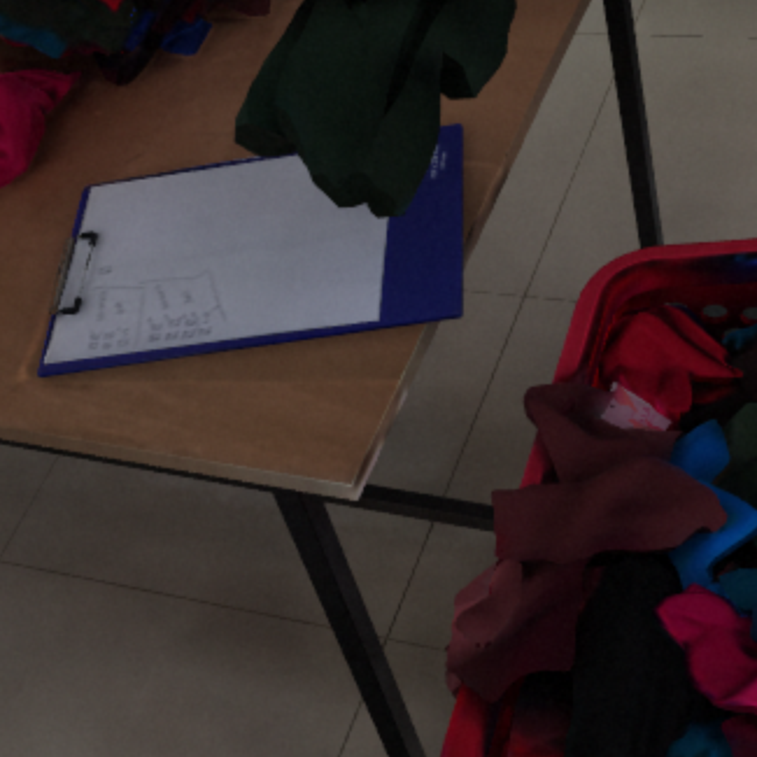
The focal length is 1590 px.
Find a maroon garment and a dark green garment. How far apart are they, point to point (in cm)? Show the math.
Maroon garment: pixel (669, 511), depth ≈ 94.2 cm
Dark green garment: pixel (364, 131), depth ≈ 108.8 cm
Offset in the image plane ≈ 30.8 cm
Depth offset = 108.8 - 94.2 = 14.6 cm
Straight-line distance = sqrt(offset in the image plane^2 + depth offset^2) = sqrt(30.8^2 + 14.6^2) = 34.1 cm
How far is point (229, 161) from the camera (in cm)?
141.2
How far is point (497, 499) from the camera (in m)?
1.006
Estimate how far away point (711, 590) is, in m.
0.922
